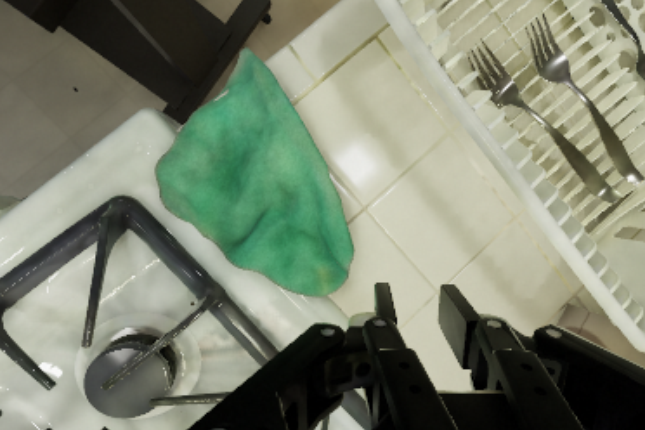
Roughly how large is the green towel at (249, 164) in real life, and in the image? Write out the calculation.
Actual size ≈ 17.6 cm
Endpoints: (190, 115), (354, 251)
Apparent size = √((354 - 190)² + (251 - 115)²) = 213 px
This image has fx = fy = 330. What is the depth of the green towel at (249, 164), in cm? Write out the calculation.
Distance = focal length × actual size / apparent size = 330 × 17.6 / 213 = 27.3 cm
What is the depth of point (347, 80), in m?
0.299
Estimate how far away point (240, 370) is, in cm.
33.3
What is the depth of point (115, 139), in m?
0.268
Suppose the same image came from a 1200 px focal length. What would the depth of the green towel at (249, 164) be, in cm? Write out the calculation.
Distance = focal length × actual size / apparent size = 1200 × 17.6 / 213 = 99.2 cm
